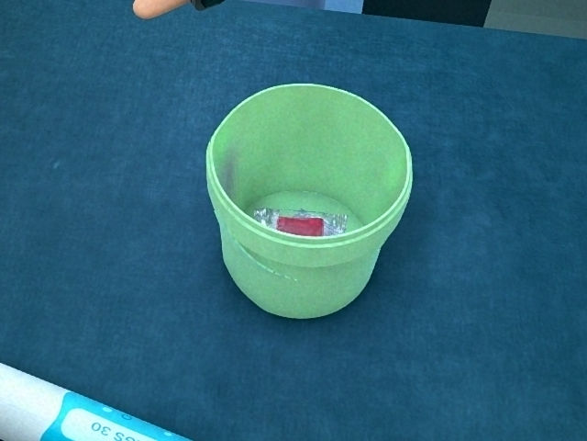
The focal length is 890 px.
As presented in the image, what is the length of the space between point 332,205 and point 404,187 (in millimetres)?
141

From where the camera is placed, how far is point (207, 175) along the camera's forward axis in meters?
0.612

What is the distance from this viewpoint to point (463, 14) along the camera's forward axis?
3.301ft

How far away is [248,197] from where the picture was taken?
28.45 inches

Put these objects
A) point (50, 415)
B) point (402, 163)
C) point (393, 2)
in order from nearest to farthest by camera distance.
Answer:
point (50, 415)
point (402, 163)
point (393, 2)

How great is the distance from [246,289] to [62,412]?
0.168 meters

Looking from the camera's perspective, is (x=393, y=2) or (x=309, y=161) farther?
(x=393, y=2)

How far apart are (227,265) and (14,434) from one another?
0.202 metres

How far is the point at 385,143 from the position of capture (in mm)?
651

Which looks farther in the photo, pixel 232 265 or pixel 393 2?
pixel 393 2

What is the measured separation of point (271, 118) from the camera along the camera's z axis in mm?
669

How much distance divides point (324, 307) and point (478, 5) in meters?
0.482

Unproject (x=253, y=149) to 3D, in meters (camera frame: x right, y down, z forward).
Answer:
(-0.031, -0.055, 0.683)

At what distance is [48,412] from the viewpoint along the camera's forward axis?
1.898 feet

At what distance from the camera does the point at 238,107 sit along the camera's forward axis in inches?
25.01

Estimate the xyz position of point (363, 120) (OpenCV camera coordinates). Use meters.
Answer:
(0.052, -0.074, 0.657)

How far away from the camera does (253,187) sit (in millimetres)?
719
